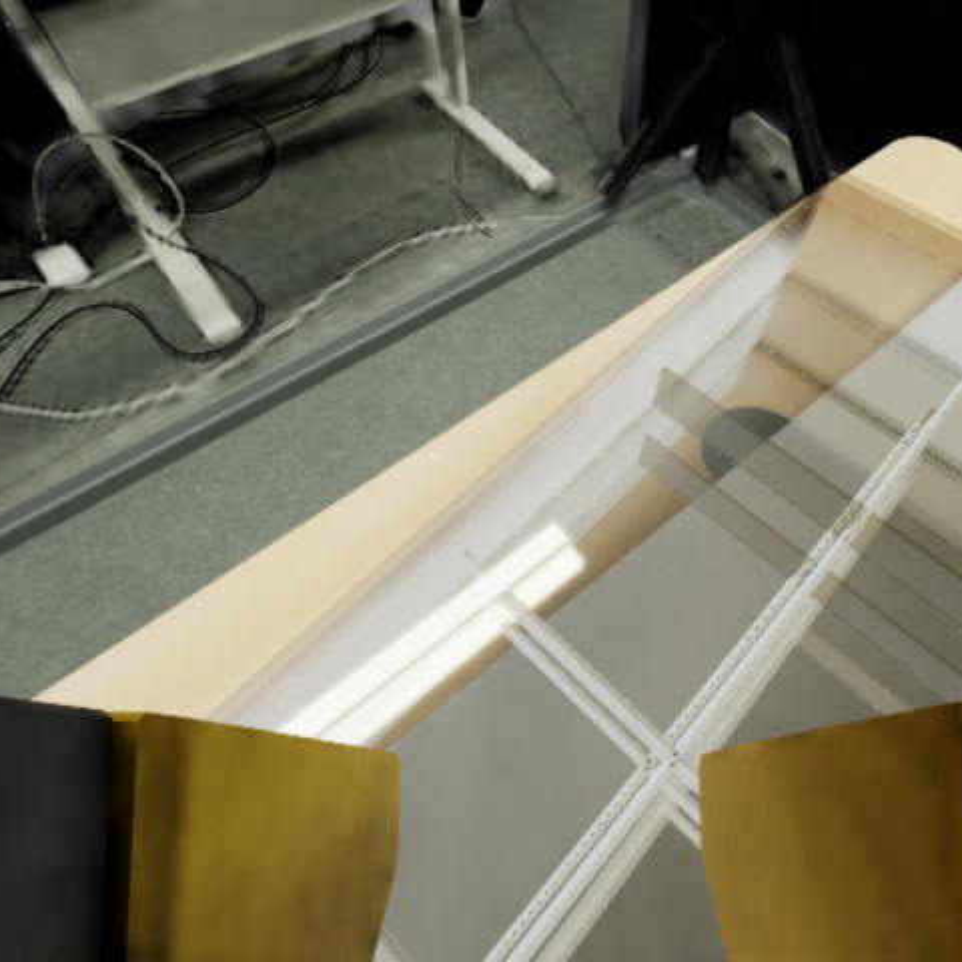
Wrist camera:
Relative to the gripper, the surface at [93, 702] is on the left.
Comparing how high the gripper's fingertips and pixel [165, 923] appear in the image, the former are higher.
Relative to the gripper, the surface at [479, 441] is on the left.
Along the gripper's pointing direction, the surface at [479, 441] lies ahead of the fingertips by 7.3 inches.
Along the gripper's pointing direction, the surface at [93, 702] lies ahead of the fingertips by 5.5 inches.
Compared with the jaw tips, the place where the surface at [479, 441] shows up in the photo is higher.
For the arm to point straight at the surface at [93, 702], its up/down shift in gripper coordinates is 1.1 inches down.
